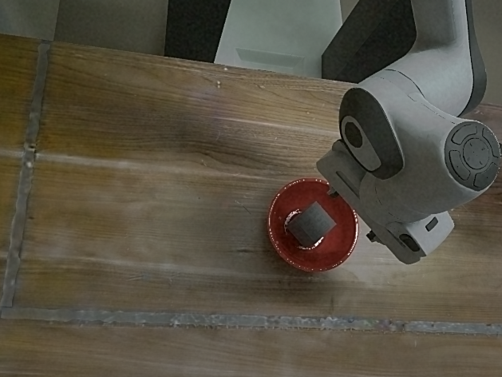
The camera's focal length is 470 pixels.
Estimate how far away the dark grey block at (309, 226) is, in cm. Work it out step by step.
True size ≈ 7.0 cm
Opposite edges: (297, 238), (325, 212)
Size in pixels = √((325 - 297)² + (238 - 212)²) = 38 px
Depth = focal length · true size / size in pixels = 470 · 7.0 / 38 = 86.6 cm
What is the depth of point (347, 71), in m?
1.350
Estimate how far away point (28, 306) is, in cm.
75.5
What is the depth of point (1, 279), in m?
0.757
